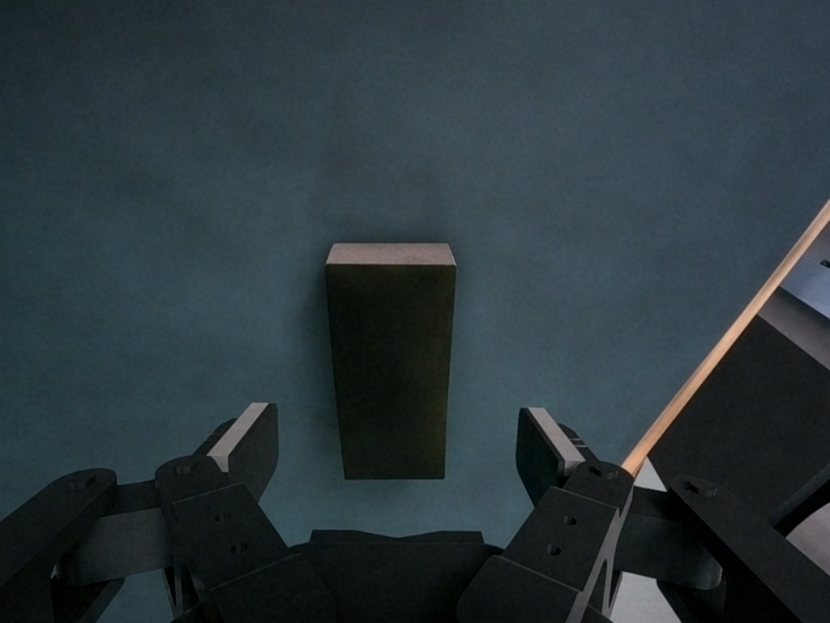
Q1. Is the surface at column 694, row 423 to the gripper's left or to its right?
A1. Right, that's it.

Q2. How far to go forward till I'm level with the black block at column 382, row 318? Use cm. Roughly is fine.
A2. 3cm in the pointing direction.

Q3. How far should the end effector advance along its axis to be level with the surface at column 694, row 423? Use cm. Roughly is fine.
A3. The surface at column 694, row 423 is 18cm ahead.

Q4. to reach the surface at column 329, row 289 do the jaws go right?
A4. no

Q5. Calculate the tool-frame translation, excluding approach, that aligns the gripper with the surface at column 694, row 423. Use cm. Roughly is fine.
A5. It's 22cm right and 8cm down.

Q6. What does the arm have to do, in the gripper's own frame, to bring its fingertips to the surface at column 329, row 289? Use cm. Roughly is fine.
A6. Move 3cm left, 4cm up and 3cm forward.

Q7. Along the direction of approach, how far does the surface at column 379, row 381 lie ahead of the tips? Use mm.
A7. Approximately 41mm.

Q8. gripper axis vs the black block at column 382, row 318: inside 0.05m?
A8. yes

